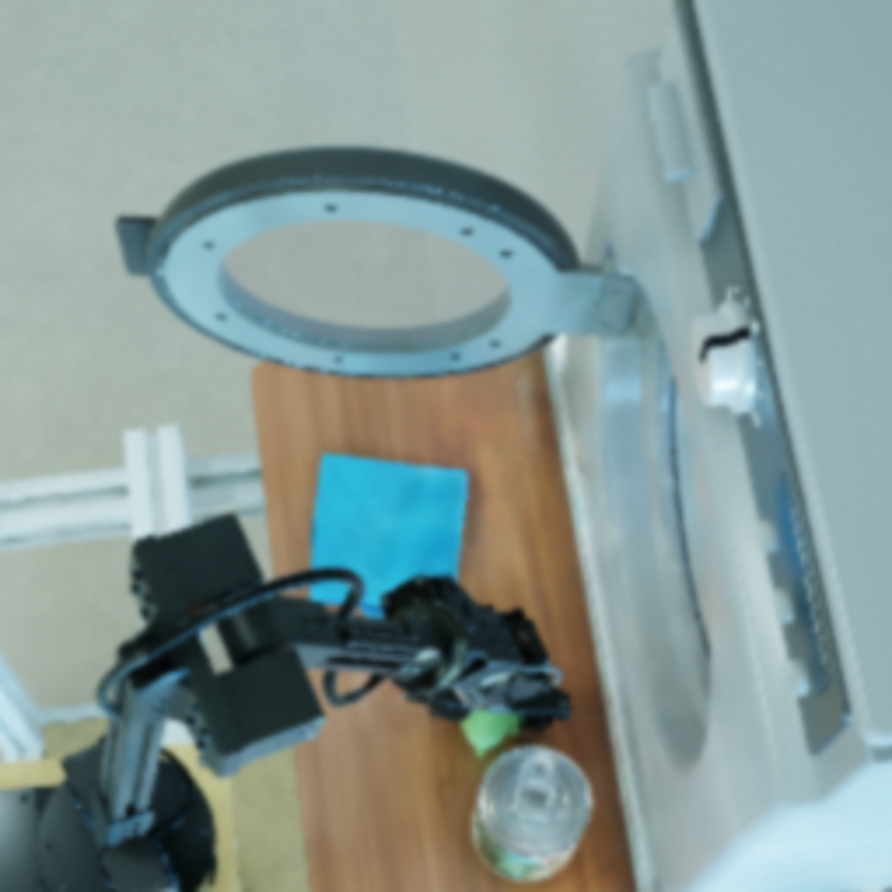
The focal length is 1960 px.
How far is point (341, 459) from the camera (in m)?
1.311
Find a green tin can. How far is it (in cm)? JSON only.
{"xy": [508, 858], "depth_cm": 116.4}
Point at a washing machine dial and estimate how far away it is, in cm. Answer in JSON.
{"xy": [736, 355], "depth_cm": 84.8}
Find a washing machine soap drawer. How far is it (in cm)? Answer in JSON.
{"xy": [704, 194], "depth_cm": 88.4}
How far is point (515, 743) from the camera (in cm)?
124.9
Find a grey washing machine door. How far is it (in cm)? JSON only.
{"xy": [477, 281], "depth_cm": 111.0}
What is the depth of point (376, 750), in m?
1.249
